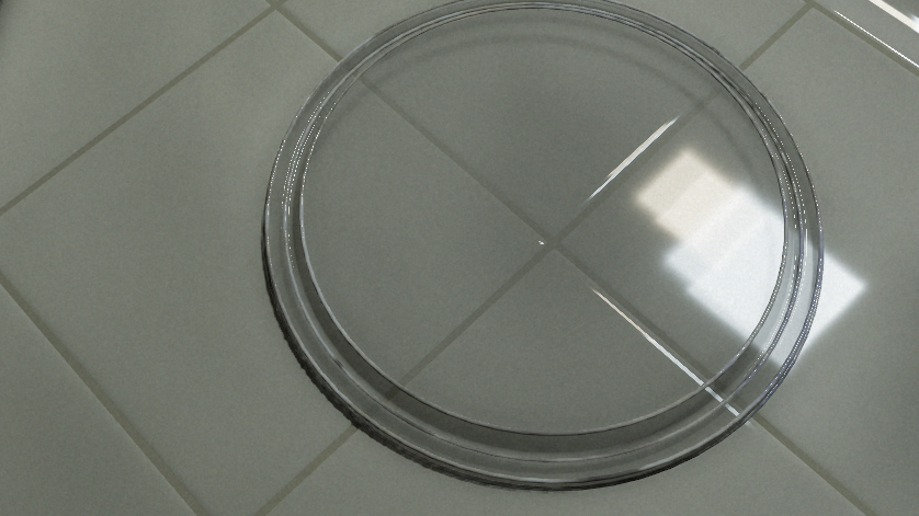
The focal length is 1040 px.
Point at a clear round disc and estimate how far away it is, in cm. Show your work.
Location: (661, 203)
Opposite edges: (270, 172), (816, 308)
Size in the image = √((816 − 270)² + (308 − 172)²) = 563 px
Physical size ≈ 20.0 cm
Distance = focal length × physical size ÷ size in the image = 1040 × 20.0 ÷ 563 = 36.9 cm
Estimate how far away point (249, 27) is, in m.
0.43
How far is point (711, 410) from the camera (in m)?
0.34
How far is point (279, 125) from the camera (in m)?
0.41
